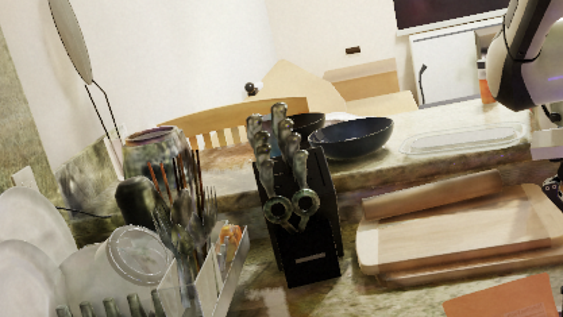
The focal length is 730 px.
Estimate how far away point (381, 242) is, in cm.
131.0
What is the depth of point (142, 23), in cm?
225.6
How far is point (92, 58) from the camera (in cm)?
185.4
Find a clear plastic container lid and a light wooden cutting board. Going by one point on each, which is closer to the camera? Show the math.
Clear plastic container lid: at (427, 149), depth ≈ 146.8 cm
Light wooden cutting board: at (457, 239), depth ≈ 125.1 cm
Depths: 125.1 < 146.8
Closer to the camera: light wooden cutting board
